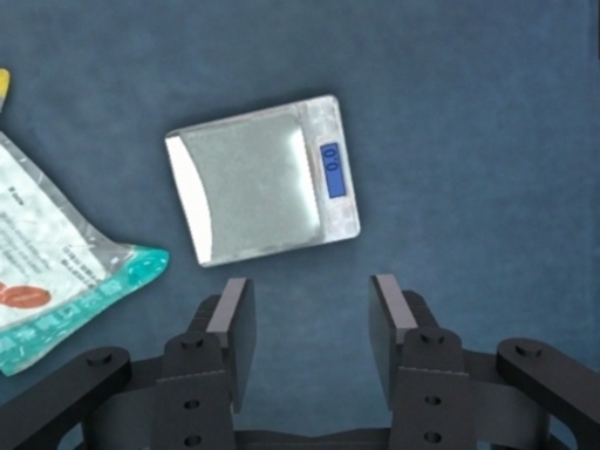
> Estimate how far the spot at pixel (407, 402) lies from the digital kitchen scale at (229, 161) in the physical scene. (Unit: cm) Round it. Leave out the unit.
30
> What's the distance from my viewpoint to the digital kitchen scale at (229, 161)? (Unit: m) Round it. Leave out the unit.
0.37
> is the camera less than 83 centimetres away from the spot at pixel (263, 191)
yes
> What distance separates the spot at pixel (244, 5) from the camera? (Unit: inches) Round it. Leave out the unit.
14
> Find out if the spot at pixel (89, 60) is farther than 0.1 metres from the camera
yes
